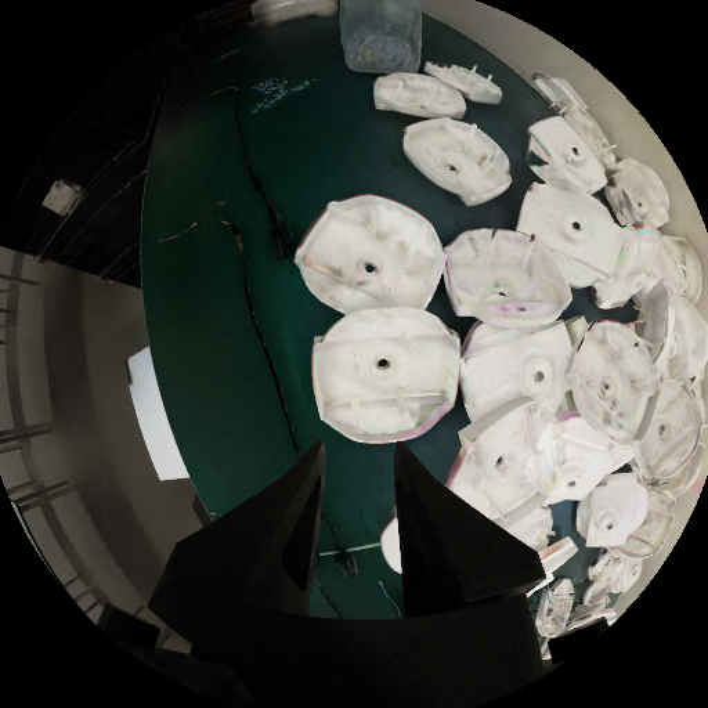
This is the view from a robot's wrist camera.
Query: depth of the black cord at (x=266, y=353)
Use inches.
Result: 9
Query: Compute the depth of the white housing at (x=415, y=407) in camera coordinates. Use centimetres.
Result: 20
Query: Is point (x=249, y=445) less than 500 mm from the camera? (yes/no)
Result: Yes.
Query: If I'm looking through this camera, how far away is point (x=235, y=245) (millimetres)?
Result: 225
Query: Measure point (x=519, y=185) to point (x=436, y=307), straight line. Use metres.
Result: 0.20
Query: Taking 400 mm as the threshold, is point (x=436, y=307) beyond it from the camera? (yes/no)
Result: No.
